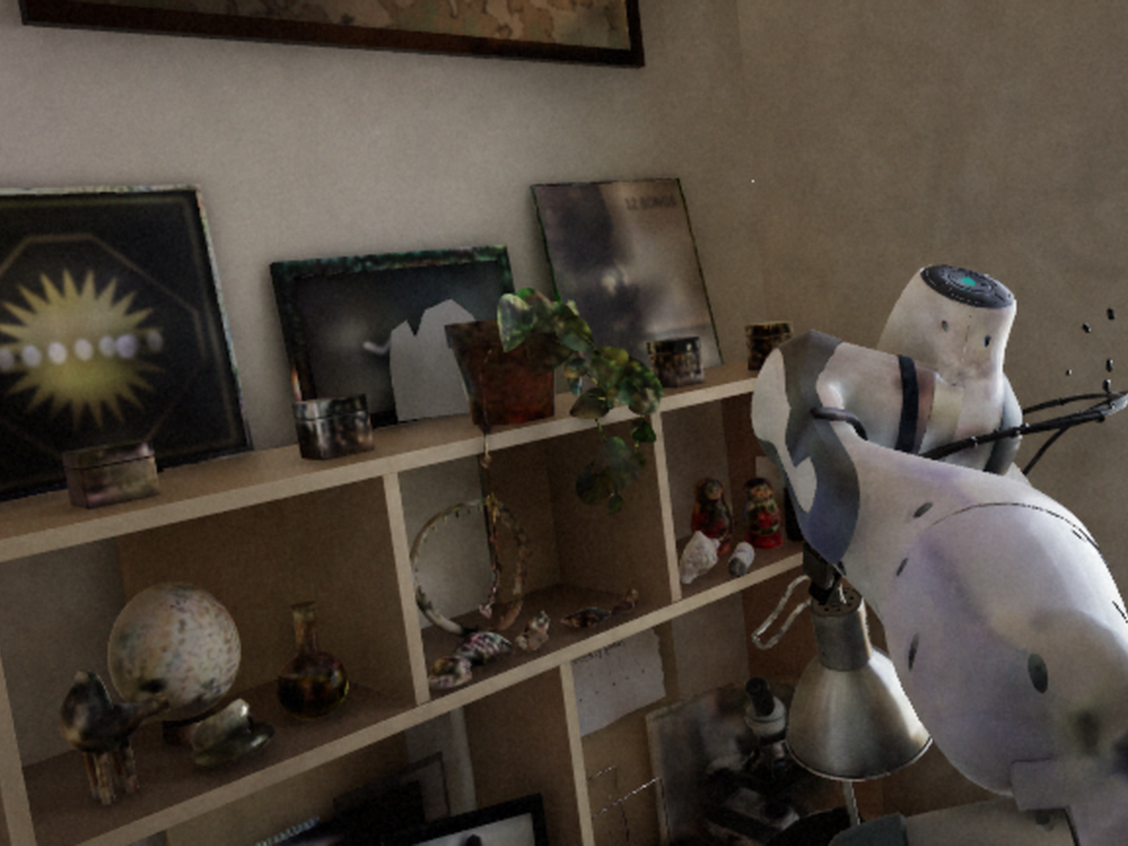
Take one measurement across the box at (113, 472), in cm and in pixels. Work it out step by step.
Real size ≈ 5.5 cm
Edge pixels: (109, 444), (119, 503)
Apparent size = √((119 − 109)² + (503 − 444)²) = 60 px
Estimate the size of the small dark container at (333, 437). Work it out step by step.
Real size ≈ 7.6 cm
Edge pixels: (297, 433), (370, 420)
Apparent size = √((370 − 297)² + (433 − 420)²) = 74 px
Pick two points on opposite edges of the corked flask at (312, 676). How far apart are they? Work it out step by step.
Real size ≈ 12.5 cm
Edge pixels: (312, 601), (312, 720)
Apparent size = 720 − 601 = 119 px
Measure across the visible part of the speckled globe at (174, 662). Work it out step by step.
Real size ≈ 14.0 cm
Edge pixels: (174, 582), (174, 720)
Apparent size = 720 − 582 = 138 px
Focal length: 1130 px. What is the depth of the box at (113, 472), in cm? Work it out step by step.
Depth = focal length × real size ÷ apparent size = 1130 × 5.5 ÷ 60 = 103.6 cm
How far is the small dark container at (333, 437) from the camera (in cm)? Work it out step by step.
Depth = focal length × real size ÷ apparent size = 1130 × 7.6 ÷ 74 = 116.1 cm
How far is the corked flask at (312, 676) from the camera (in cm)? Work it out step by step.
Depth = focal length × real size ÷ apparent size = 1130 × 12.5 ÷ 119 = 118.7 cm
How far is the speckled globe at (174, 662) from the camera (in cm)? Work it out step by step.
Depth = focal length × real size ÷ apparent size = 1130 × 14.0 ÷ 138 = 114.6 cm
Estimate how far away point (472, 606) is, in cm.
156.4
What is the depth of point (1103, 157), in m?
1.56
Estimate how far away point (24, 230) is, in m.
1.15
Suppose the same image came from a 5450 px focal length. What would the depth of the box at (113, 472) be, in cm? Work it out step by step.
Depth = focal length × real size ÷ apparent size = 5450 × 5.5 ÷ 60 = 499.6 cm
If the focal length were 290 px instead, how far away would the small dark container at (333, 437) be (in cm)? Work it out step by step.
Depth = focal length × real size ÷ apparent size = 290 × 7.6 ÷ 74 = 29.8 cm
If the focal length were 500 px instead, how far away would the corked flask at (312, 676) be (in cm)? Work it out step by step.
Depth = focal length × real size ÷ apparent size = 500 × 12.5 ÷ 119 = 52.5 cm
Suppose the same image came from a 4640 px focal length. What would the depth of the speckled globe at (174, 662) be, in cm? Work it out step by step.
Depth = focal length × real size ÷ apparent size = 4640 × 14.0 ÷ 138 = 470.7 cm
